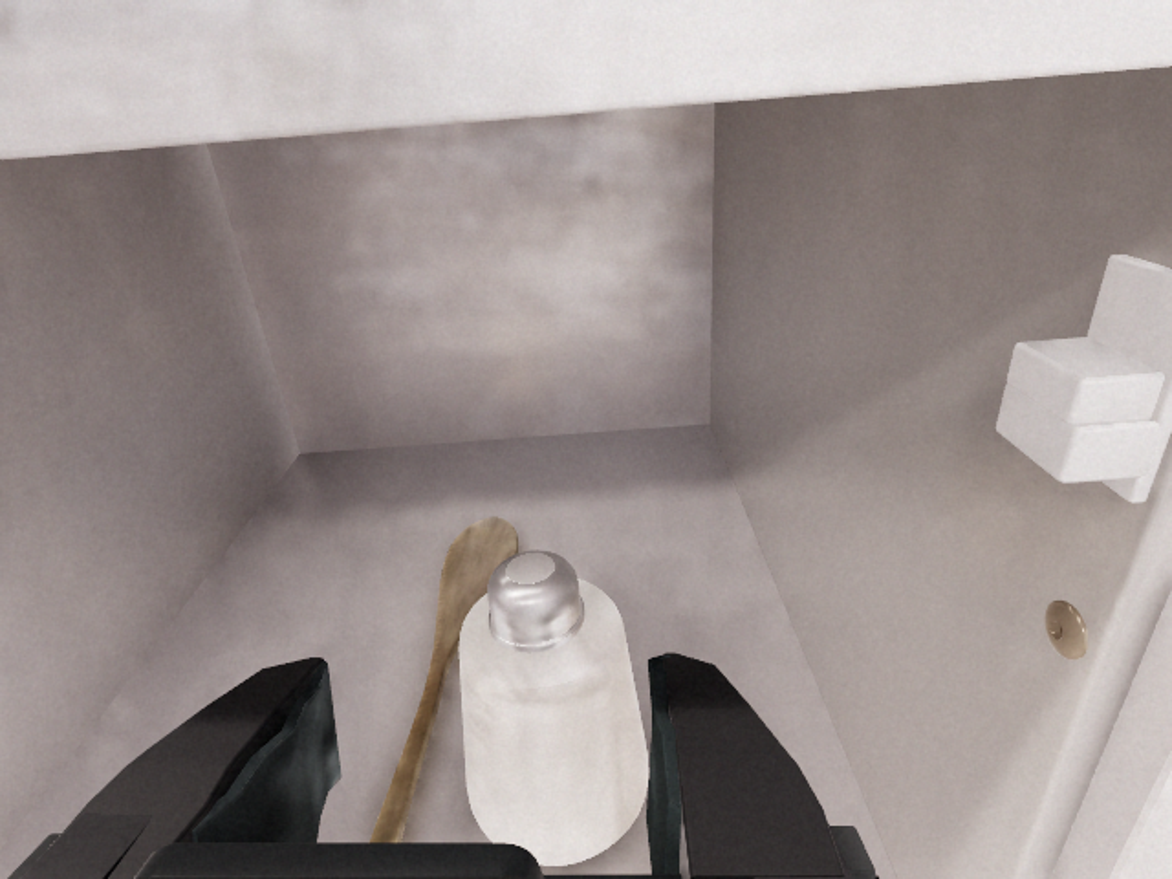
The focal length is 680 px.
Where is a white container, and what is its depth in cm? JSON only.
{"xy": [553, 660], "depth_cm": 15.1}
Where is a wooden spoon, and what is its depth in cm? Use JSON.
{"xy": [499, 539], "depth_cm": 28.9}
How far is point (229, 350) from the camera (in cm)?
31.7
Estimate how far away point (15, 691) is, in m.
0.192
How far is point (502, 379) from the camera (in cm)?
36.5
